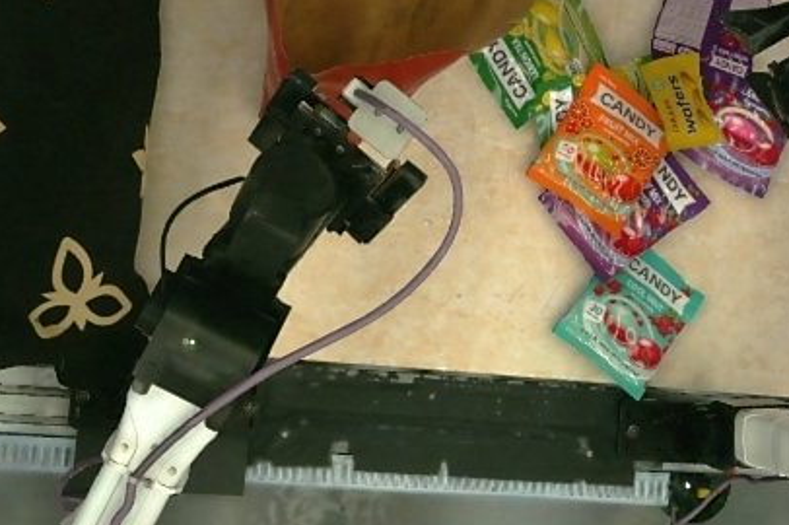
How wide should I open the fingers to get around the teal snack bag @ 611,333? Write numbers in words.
one hundred twenty-one millimetres
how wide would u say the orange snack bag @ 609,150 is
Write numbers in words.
one hundred twenty-one millimetres
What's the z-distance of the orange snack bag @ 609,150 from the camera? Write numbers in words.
one thousand one hundred forty-seven millimetres
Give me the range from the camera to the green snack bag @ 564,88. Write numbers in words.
one thousand one hundred sixty-four millimetres
